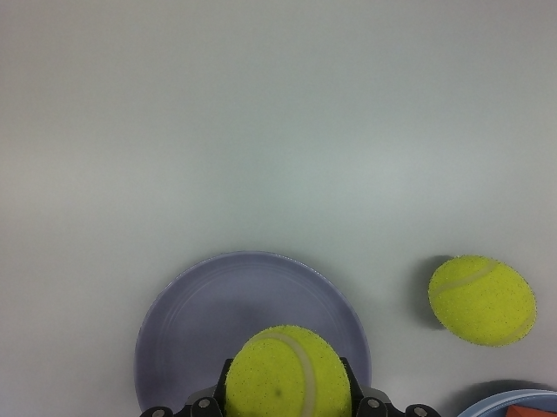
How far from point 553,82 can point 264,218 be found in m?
0.293

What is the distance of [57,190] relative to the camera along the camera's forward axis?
258 mm

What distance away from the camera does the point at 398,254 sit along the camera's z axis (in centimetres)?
24.7

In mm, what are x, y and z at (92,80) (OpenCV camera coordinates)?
(-180, -124, 257)

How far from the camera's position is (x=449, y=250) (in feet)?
0.805

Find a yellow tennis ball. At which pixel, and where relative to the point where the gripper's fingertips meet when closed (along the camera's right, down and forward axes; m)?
[490,301], offset (0.140, -0.039, 0.011)

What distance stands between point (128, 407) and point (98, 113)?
285mm

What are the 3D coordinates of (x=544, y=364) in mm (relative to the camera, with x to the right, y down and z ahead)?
(242, 142, 242)

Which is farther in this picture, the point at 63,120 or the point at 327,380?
the point at 63,120

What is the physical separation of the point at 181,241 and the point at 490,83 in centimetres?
32.3

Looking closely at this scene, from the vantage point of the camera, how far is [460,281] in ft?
0.644

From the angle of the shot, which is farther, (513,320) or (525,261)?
(525,261)

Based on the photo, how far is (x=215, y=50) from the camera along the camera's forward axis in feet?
0.831

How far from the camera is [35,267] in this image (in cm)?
25.8

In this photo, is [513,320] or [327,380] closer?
[327,380]

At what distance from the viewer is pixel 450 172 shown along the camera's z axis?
0.806 ft

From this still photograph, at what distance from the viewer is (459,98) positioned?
0.246 metres

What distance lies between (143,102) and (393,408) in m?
0.299
